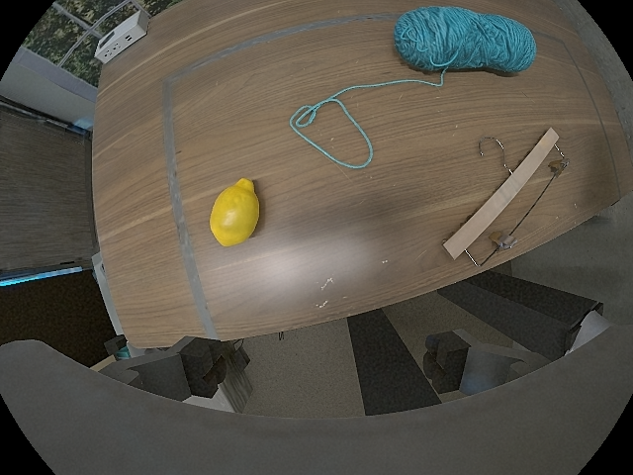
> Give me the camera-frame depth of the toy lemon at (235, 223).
26.6 cm
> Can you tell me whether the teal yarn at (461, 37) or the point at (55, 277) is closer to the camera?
The teal yarn at (461, 37)
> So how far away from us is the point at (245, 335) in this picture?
32.9 cm
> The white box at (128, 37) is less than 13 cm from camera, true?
Nope
